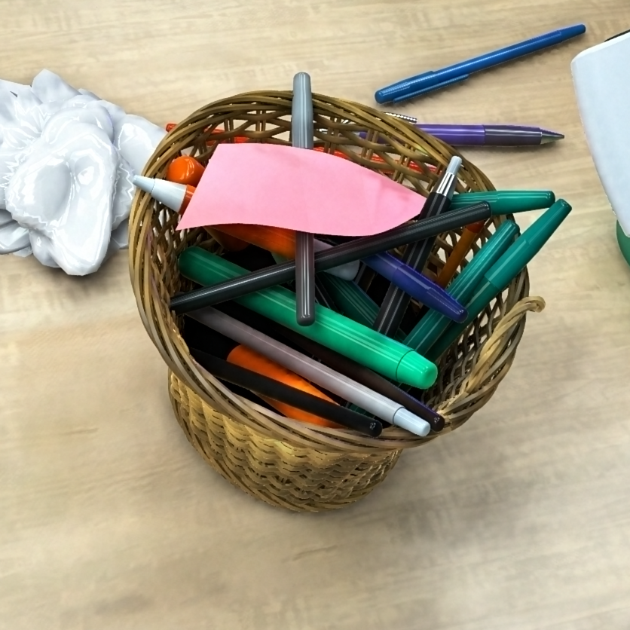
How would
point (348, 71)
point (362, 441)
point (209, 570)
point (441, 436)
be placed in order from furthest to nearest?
point (348, 71)
point (441, 436)
point (209, 570)
point (362, 441)

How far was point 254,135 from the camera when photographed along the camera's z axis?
2.278 feet

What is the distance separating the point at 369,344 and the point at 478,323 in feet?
0.205

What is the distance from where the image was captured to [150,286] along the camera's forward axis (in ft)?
2.023

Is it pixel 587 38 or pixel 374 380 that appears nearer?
pixel 374 380

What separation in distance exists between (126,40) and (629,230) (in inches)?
17.45

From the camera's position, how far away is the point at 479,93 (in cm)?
87.8

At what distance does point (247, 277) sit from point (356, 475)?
10.1 centimetres

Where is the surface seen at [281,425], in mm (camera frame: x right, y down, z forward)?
(-13, 43, 598)

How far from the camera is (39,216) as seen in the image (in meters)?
0.749

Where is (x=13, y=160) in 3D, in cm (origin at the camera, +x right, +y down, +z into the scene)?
(-15.3, -7.9, 76.9)

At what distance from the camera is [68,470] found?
0.697 meters

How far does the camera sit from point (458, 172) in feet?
2.233

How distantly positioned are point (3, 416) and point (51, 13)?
26.2 centimetres

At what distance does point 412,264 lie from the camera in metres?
0.656

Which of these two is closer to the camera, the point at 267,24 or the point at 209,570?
the point at 209,570

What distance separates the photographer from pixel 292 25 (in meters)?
0.882
